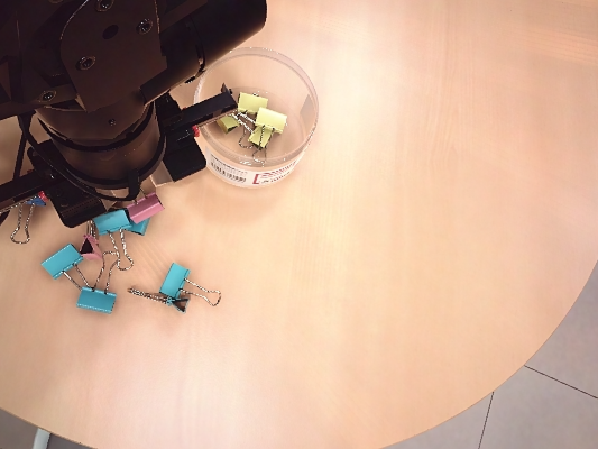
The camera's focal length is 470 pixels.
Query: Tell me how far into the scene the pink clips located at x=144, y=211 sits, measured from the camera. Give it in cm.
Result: approximately 37.7 cm
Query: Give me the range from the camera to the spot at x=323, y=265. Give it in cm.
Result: approximately 41.9 cm
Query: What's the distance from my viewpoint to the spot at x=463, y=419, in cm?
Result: approximately 119.9 cm
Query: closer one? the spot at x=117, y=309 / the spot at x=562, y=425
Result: the spot at x=117, y=309
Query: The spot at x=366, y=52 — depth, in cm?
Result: approximately 48.1 cm
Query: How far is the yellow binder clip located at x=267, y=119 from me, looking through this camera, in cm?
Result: approximately 41.9 cm
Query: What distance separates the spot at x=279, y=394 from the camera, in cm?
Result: approximately 38.7 cm
